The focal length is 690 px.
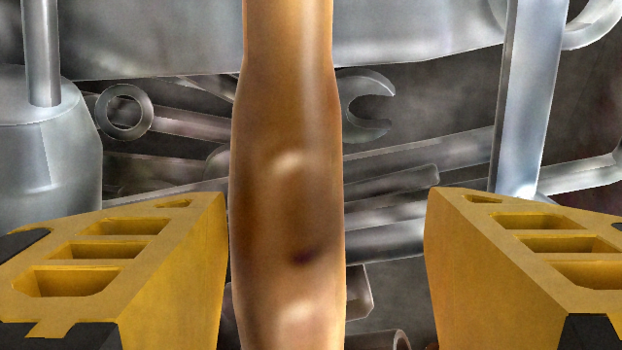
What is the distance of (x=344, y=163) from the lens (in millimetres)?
156

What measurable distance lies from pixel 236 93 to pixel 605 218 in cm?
6.2

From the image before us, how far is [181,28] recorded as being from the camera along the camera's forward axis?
0.450ft

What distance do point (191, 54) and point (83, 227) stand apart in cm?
5.3

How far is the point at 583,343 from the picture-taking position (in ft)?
0.20

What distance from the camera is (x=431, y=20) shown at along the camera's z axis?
137 millimetres

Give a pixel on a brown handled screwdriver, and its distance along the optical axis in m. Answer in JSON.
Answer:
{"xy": [265, 263], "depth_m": 0.127}

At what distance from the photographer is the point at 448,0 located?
13.5 centimetres

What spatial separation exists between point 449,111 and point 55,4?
98 millimetres

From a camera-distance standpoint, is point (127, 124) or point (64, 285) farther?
point (127, 124)

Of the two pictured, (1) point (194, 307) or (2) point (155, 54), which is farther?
(2) point (155, 54)

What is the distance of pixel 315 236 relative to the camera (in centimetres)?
12.5

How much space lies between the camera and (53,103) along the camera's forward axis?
0.410ft

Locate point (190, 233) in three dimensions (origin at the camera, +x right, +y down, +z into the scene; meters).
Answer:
(-0.017, 0.008, 0.097)

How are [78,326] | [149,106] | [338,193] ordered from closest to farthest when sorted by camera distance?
1. [78,326]
2. [338,193]
3. [149,106]

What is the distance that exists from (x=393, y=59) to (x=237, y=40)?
32 millimetres

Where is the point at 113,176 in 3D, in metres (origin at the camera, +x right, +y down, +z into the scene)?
(-0.049, 0.000, 0.170)

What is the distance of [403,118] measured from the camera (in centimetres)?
17.4
